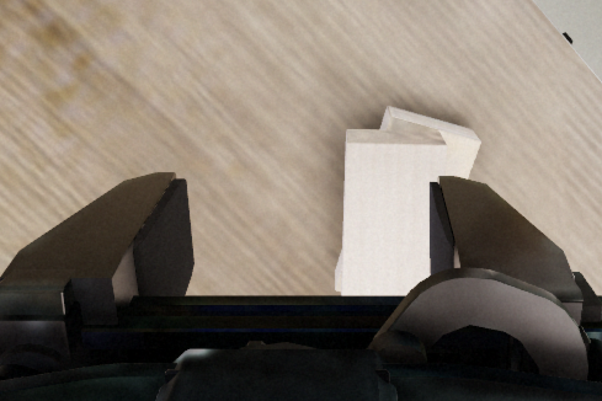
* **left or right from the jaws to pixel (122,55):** left
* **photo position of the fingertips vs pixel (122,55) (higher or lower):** lower
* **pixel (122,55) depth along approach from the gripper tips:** 7.3 cm
